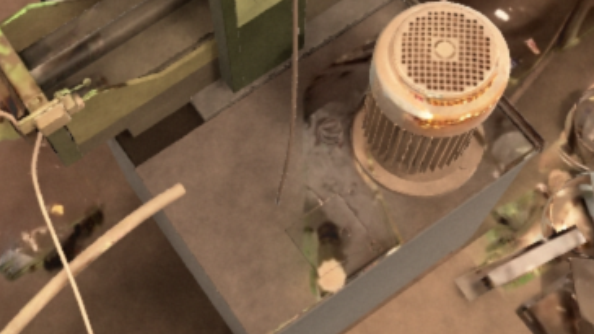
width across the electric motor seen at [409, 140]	19 cm.
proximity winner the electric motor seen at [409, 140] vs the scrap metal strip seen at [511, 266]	The electric motor.
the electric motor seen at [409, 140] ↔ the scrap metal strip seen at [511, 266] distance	91 cm.
